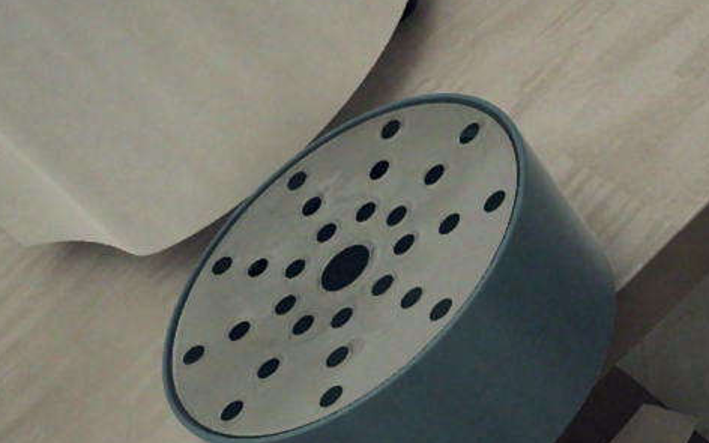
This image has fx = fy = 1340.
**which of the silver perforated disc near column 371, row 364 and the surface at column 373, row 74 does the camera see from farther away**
surface at column 373, row 74

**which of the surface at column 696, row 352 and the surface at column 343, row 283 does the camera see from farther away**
surface at column 696, row 352

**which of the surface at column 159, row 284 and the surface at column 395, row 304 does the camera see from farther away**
surface at column 159, row 284

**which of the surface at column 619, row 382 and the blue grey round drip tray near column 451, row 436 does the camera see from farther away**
surface at column 619, row 382

